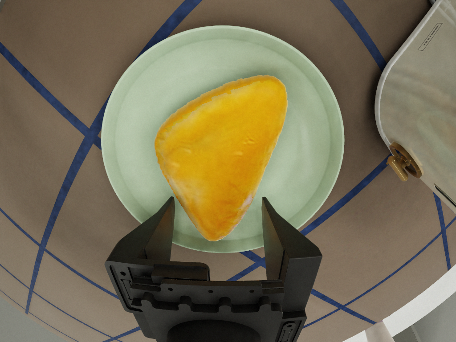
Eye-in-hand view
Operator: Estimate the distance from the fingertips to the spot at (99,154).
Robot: 4.9 inches.
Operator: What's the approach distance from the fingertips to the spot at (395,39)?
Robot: 0.4 inches.
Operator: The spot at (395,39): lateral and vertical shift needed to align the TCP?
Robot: Right: 6.4 inches, up: 6.1 inches.
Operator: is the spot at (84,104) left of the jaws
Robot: Yes.
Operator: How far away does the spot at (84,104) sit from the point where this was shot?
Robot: 6.9 inches.
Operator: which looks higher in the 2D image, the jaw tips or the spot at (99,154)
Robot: The spot at (99,154).
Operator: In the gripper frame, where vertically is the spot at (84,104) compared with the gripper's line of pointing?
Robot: Up: 3.4 inches.
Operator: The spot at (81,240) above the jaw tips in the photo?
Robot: No.
